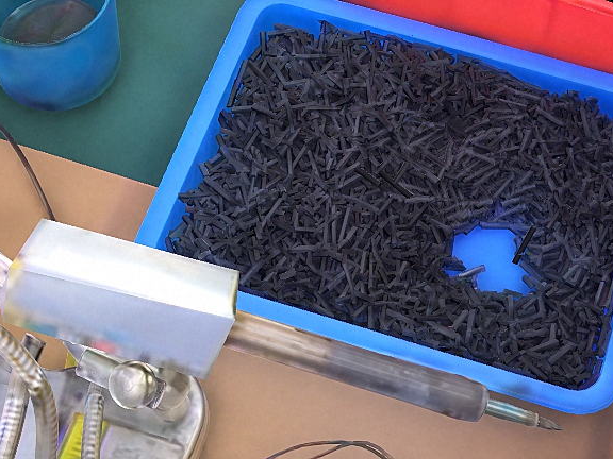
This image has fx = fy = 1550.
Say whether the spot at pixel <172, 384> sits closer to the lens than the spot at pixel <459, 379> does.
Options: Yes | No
No

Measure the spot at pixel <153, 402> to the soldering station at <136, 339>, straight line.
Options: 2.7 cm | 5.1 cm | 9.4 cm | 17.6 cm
2.7 cm

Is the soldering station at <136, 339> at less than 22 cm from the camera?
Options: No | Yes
No

